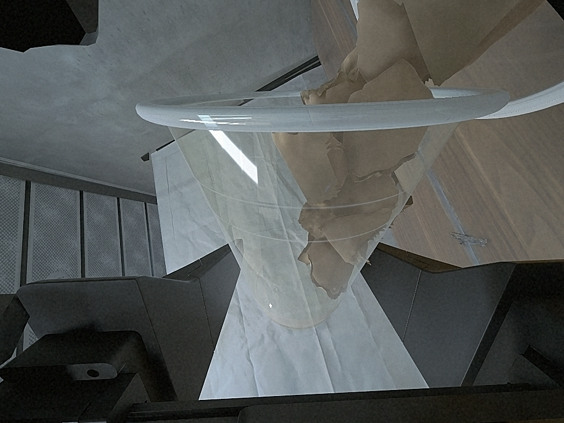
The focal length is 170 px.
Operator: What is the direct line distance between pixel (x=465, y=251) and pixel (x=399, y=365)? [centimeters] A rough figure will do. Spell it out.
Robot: forty-two centimetres
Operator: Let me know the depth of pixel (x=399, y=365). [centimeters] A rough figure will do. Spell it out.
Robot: forty-six centimetres
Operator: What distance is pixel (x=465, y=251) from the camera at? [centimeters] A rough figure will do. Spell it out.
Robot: twenty-six centimetres
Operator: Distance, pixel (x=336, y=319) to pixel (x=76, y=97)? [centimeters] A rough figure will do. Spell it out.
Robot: one hundred twenty-six centimetres
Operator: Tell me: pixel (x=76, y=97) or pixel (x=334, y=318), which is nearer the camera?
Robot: pixel (x=334, y=318)
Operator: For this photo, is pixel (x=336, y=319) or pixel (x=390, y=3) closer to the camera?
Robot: pixel (x=390, y=3)
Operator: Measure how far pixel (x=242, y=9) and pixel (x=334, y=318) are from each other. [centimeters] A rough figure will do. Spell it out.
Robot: one hundred three centimetres
